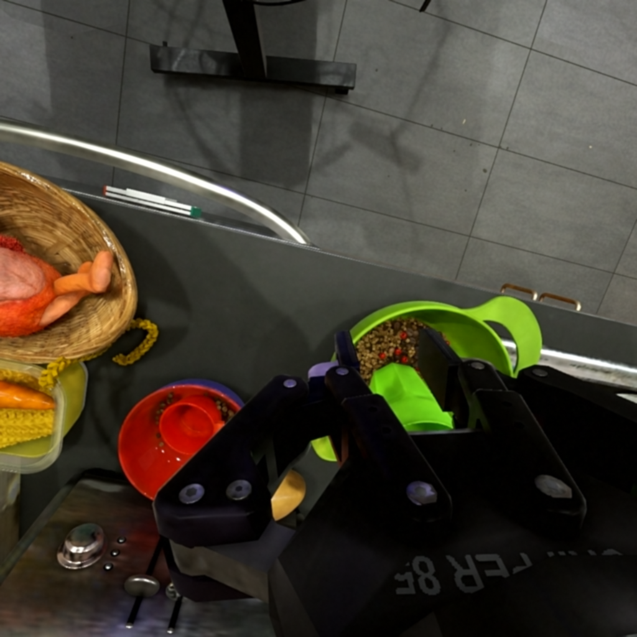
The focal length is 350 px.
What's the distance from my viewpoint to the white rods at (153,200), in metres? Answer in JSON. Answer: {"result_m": 0.396}
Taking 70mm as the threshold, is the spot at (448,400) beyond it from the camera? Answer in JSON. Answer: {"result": true}
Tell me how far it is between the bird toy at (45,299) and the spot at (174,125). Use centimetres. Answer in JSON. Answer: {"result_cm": 99.9}
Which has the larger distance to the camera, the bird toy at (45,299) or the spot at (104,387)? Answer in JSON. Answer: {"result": "spot at (104,387)"}
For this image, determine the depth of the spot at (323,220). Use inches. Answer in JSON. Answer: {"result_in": 47.6}
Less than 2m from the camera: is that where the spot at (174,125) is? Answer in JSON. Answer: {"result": true}
